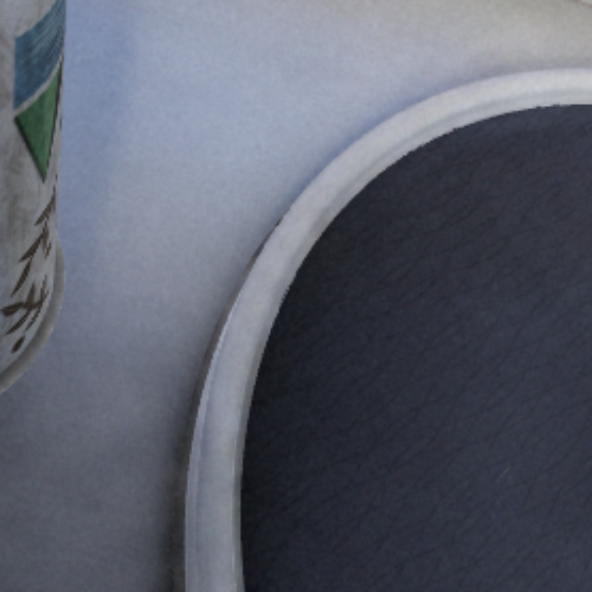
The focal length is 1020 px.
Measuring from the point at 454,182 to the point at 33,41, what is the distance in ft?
0.944

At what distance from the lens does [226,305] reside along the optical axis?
39.2 cm

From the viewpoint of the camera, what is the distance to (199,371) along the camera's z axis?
1.236 feet

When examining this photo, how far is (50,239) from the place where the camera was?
0.233m

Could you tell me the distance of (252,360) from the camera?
0.365 metres

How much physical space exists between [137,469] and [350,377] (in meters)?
0.082

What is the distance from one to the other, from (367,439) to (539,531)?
0.070 meters

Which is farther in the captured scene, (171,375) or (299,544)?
(171,375)

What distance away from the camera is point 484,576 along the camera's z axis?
13.90 inches

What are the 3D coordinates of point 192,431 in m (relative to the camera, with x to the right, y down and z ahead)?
(-0.036, 0.047, 0.363)

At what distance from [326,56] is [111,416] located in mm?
209

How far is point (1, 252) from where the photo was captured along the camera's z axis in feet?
0.683

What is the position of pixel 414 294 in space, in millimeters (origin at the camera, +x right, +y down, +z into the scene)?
(47, 0, 403)

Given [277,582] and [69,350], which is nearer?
[277,582]

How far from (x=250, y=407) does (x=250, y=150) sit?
0.131 m

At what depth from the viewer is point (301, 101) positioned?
1.520ft

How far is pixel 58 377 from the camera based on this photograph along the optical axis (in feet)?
1.213

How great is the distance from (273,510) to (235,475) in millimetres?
17

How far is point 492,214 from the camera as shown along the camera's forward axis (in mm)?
434

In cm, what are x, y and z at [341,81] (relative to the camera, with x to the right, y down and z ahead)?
(2.1, -10.1, 47.6)

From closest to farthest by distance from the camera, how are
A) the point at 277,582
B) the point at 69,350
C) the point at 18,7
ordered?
the point at 18,7
the point at 277,582
the point at 69,350

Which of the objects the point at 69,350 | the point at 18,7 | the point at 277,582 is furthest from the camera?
the point at 69,350
